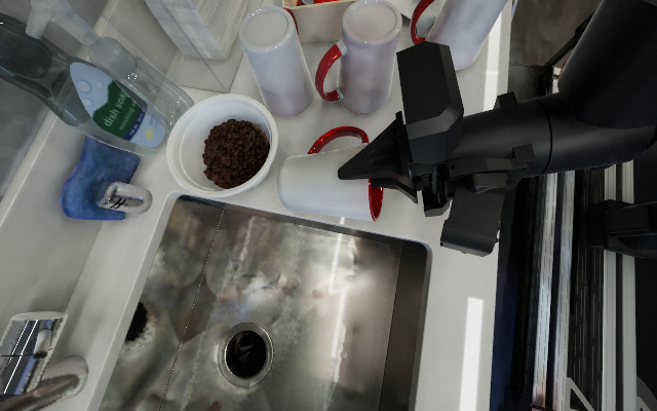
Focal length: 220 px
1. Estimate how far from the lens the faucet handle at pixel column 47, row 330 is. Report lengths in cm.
About 25.3 cm from the camera.
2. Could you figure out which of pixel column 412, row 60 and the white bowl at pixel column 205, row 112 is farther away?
The white bowl at pixel column 205, row 112 is deeper.
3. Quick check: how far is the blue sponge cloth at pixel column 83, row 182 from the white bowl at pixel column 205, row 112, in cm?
18.3 cm or so.
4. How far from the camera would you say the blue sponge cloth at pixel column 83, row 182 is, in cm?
It's about 29.8 cm away.
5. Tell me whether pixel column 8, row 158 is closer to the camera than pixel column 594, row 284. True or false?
True.
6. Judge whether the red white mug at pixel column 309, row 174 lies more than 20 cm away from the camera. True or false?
True.
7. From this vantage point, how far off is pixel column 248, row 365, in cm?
Roughly 48.4 cm.
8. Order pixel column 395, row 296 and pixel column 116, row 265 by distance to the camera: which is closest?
The closer one is pixel column 116, row 265.
